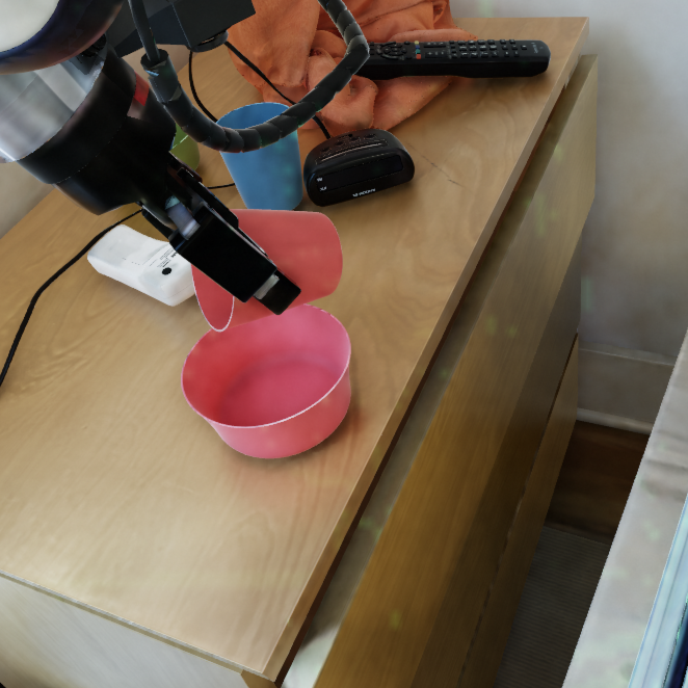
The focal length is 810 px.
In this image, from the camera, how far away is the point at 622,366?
4.446ft

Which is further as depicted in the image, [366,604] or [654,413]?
[654,413]

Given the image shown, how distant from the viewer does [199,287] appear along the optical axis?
1.760 feet

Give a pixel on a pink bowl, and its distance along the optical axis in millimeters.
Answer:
(278, 386), 601 millimeters

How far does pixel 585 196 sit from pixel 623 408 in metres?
0.530

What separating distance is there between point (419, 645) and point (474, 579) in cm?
23.0

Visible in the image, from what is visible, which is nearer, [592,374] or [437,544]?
[437,544]

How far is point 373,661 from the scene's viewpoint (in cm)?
58.0

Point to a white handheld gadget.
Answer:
(158, 273)

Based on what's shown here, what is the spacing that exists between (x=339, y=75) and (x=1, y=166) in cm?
54.4

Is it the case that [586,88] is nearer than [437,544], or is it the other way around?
[437,544]

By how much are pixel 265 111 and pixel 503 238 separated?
24.9 centimetres

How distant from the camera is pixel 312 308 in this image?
0.587 m

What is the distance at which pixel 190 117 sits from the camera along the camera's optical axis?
337mm

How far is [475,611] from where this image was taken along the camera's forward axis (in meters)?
0.927

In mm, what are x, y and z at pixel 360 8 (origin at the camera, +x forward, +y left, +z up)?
(892, -18, 368)

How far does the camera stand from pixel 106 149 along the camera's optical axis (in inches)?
15.35

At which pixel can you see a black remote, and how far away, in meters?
(529, 56), 0.838 meters

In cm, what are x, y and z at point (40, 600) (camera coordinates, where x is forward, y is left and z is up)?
(55.4, 20.8, -17.5)

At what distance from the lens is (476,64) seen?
33.01 inches
